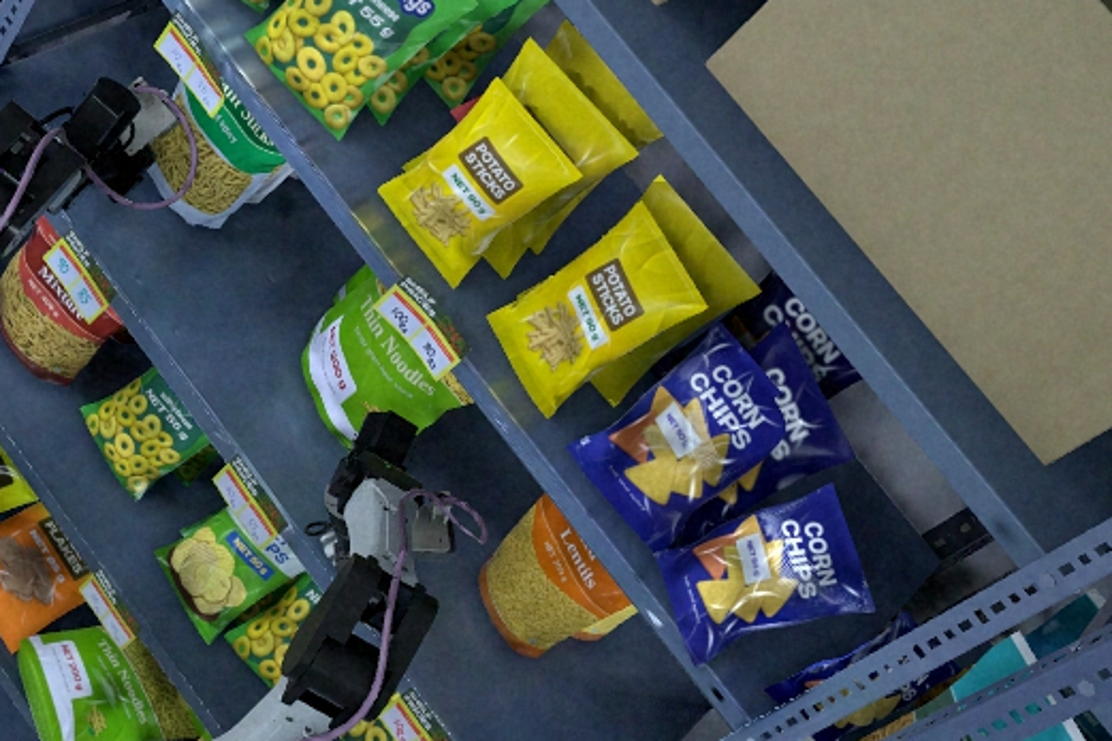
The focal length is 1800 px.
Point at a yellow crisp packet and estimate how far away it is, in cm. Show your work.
Pixel: (462, 171)
Edge pixels: (439, 141), (510, 221)
Apparent size = √((510 − 439)² + (221 − 141)²) = 107 px
Actual size ≈ 10.5 cm
Distance from the camera = focal length × actual size ÷ apparent size = 1800 × 10.5 ÷ 107 = 176.6 cm
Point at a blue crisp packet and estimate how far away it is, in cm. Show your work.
Pixel: (756, 556)
Edge pixels: (672, 609), (855, 546)
Apparent size = √((855 − 672)² + (609 − 546)²) = 194 px
Actual size ≈ 18.3 cm
Distance from the camera = focal length × actual size ÷ apparent size = 1800 × 18.3 ÷ 194 = 169.8 cm
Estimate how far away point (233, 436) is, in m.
2.060
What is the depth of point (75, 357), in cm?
237.5
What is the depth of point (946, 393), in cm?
147.9
